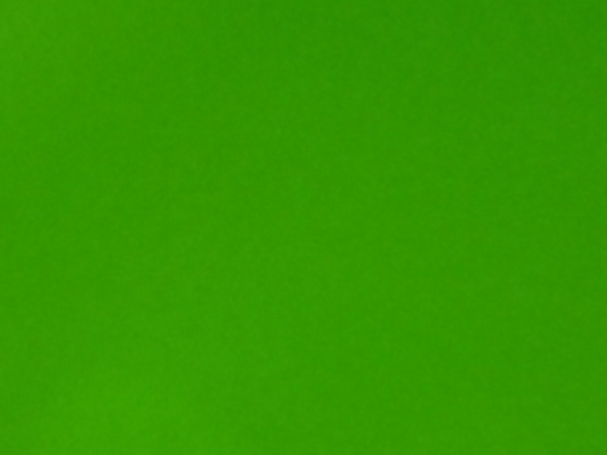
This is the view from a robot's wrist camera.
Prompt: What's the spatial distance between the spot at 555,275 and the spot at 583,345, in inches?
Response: 0.3

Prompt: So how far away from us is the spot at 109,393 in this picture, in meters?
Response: 0.131

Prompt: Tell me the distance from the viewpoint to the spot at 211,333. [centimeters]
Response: 13.4

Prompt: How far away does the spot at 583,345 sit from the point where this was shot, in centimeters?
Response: 13.4

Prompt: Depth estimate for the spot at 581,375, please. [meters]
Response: 0.133

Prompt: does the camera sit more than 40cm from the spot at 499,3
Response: No.

